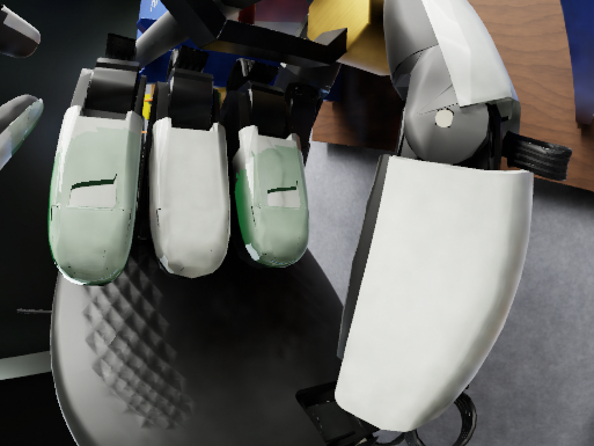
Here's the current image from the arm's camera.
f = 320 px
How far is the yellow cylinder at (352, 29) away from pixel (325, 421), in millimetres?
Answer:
approximately 101 millimetres
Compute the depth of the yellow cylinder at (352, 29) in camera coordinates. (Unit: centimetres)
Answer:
approximately 7.3 centimetres
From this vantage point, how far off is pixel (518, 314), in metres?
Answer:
approximately 0.133 metres
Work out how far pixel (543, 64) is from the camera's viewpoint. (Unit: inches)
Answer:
approximately 3.8 inches
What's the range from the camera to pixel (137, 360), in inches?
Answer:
approximately 2.4 inches
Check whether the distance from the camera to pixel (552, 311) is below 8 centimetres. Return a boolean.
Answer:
false
